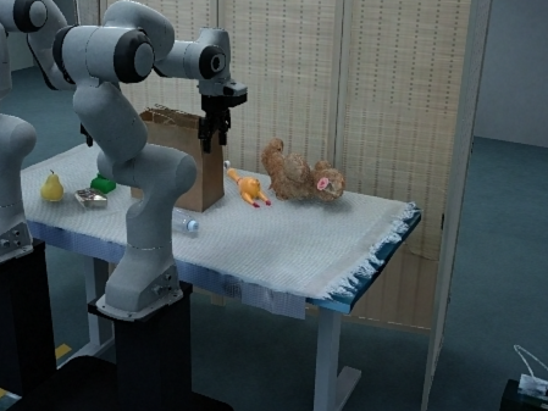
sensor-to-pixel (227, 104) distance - 1.8 m
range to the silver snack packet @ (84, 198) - 2.2 m
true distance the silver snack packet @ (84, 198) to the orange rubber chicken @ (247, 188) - 0.5 m
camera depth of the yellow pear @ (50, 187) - 2.3 m
